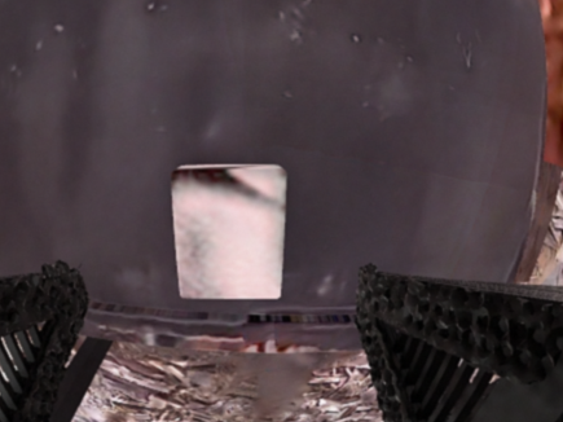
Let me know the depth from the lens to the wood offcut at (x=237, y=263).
about 5.7 inches
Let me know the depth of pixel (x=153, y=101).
about 5.6 inches
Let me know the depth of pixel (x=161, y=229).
about 6.3 inches
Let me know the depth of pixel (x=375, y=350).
about 3.0 inches
